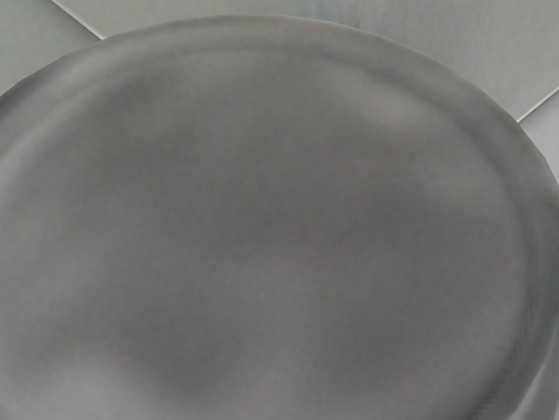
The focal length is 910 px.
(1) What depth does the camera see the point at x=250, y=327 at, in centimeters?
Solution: 7.2
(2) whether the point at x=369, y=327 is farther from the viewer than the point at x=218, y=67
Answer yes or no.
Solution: no
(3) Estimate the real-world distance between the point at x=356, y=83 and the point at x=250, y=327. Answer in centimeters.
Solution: 3.1
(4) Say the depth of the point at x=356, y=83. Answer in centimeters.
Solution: 9.1
